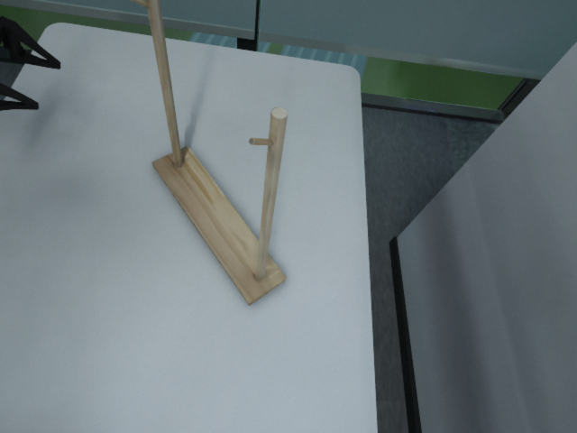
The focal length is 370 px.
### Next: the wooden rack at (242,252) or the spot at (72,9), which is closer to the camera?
wooden rack at (242,252)

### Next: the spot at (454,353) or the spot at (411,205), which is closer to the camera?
spot at (454,353)

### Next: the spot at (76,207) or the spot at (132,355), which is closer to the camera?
spot at (132,355)

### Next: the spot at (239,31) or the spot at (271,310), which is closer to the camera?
spot at (271,310)

